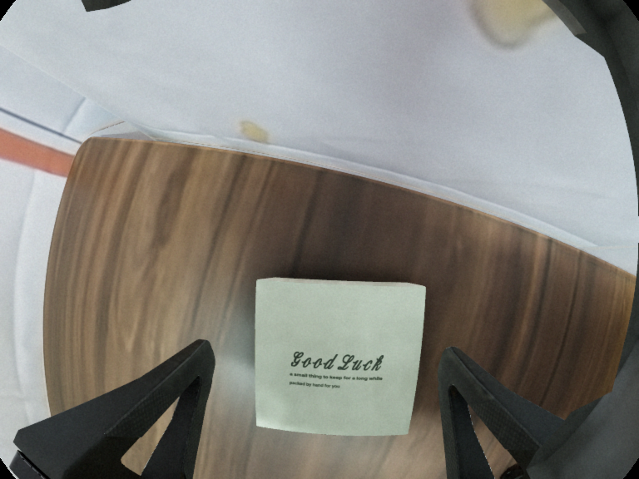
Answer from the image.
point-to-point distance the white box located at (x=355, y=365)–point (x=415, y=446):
98 millimeters
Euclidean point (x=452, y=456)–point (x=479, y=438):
112 millimeters
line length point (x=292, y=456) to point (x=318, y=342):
107 millimeters
